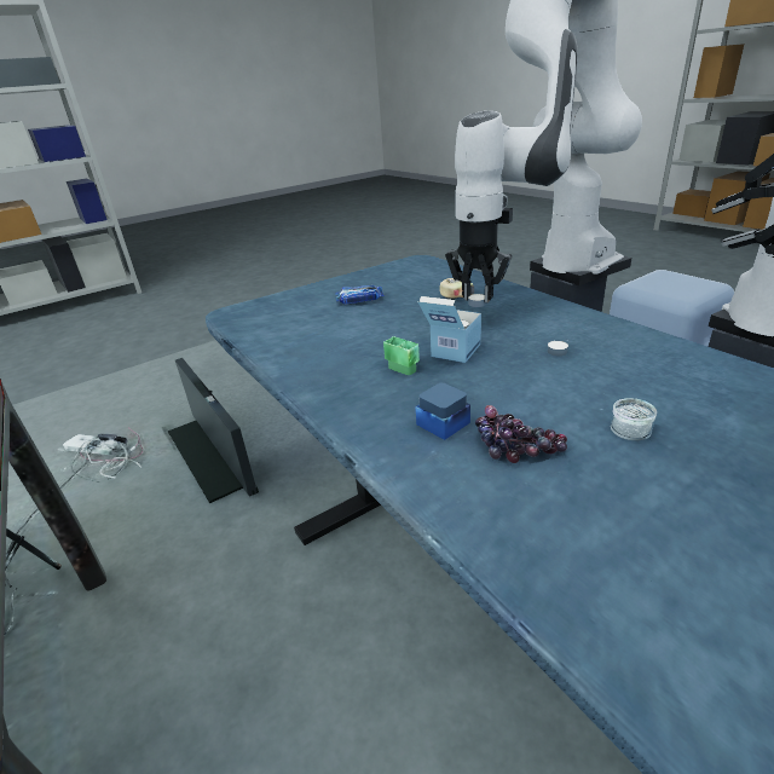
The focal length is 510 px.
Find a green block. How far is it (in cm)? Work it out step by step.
Position in the image: (403, 353)
Opposite edges: (384, 350), (418, 361)
Span in the image = sqrt((418 - 384)^2 + (361 - 350)^2) = 36 px
Actual span: about 6.8 cm
Depth = focal length * actual span / span in the image = 510 * 6.8 / 36 = 96.3 cm
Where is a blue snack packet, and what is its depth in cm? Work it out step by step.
Position in the image: (371, 293)
Opposite edges: (336, 295), (383, 292)
Span in the image = sqrt((383 - 336)^2 + (295 - 292)^2) = 47 px
Actual span: about 12.1 cm
Depth = focal length * actual span / span in the image = 510 * 12.1 / 47 = 131.3 cm
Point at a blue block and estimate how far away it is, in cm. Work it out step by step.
Position in the image: (445, 413)
Opposite edges: (419, 400), (470, 422)
Span in the image = sqrt((470 - 419)^2 + (422 - 400)^2) = 56 px
Actual span: about 9.2 cm
Depth = focal length * actual span / span in the image = 510 * 9.2 / 56 = 83.8 cm
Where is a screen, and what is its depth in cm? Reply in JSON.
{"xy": [195, 440], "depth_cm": 214.8}
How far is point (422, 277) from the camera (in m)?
1.443
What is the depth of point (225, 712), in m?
1.209
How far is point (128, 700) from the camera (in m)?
1.251
